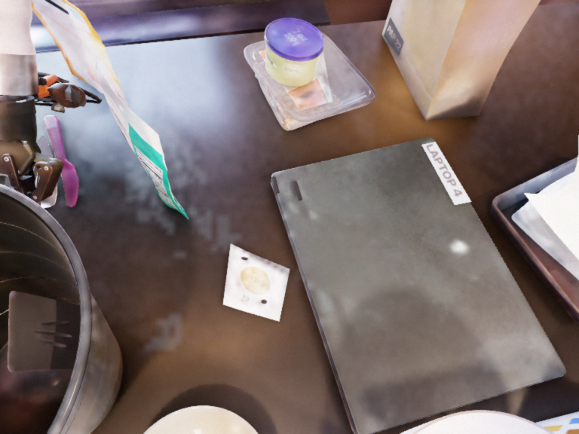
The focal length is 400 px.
Of the two, the metal turner located at (19, 334) and the small white packet located at (267, 282), which is closest to the camera?
It's the metal turner.

What distance separates the snack pouch located at (153, 154) from the camera?
Around 45.8 cm.

how far the metal turner located at (19, 334) from the spot at pixel (99, 169)
~40.8 cm

I'm wondering how far the closed laptop located at (405, 303) is from the snack pouch located at (153, 154).
Roughly 38.2 cm in a straight line.

Check: the closed laptop located at (405, 303) nearer than 130 cm to camera?
Yes

What is the true 3D distance from the purple plastic knife located at (49, 121) to the small white packet located at (267, 282)?
Around 44.5 cm.

